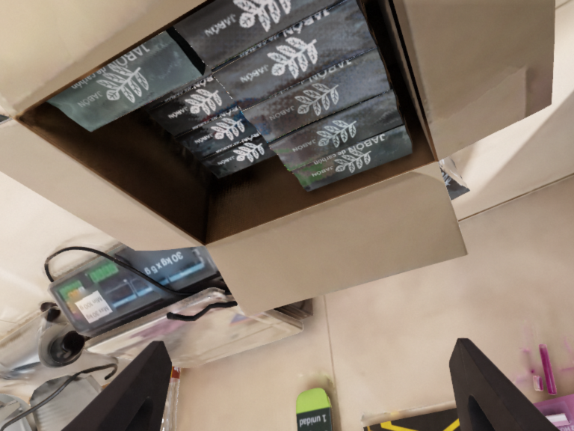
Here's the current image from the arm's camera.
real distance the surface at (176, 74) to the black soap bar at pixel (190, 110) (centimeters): 10.2
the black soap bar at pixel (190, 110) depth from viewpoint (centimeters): 34.3
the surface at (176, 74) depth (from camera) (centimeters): 24.2
